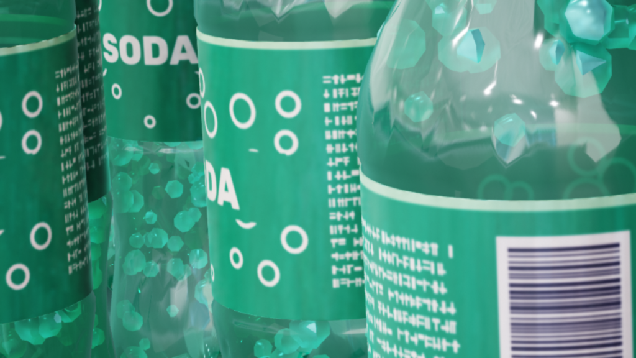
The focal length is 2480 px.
how far away is point column 298, row 194 from the camera in this shot 58.3 cm
What depth does the camera see point column 331, row 86 at? 57.6 cm
How far is point column 433, row 342 from where the picture was taken? 41.5 cm
Which one is less deep in the scene, point column 148, row 38 or point column 622, row 352? point column 622, row 352
